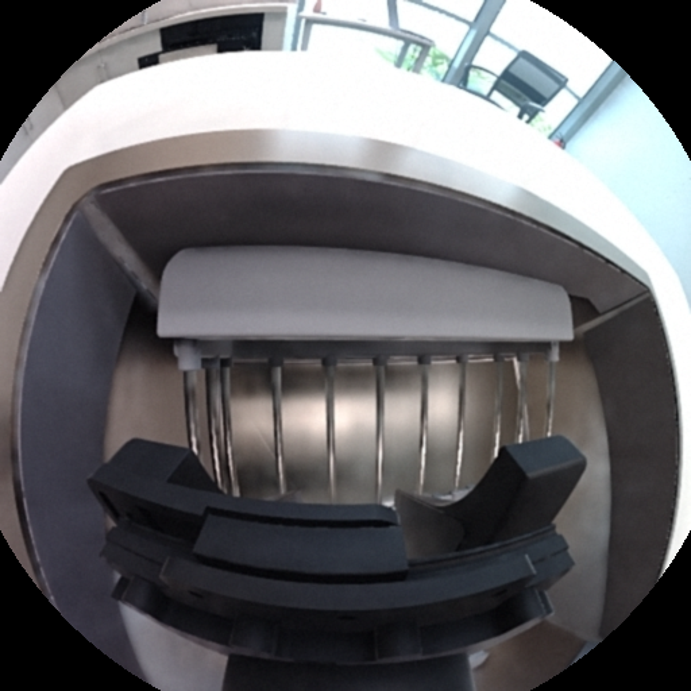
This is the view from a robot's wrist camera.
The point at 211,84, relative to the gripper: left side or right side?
left
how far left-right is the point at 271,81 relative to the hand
left by 0.037m
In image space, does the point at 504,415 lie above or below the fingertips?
above
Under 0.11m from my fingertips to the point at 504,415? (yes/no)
no
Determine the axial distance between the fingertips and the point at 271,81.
0.014m
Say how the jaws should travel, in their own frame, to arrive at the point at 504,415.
right by 0.189m, down by 0.041m, forward by 0.135m
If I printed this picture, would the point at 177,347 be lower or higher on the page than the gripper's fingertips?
higher
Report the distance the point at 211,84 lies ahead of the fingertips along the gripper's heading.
0.008m
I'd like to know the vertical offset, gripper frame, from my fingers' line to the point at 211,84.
up by 0.226m
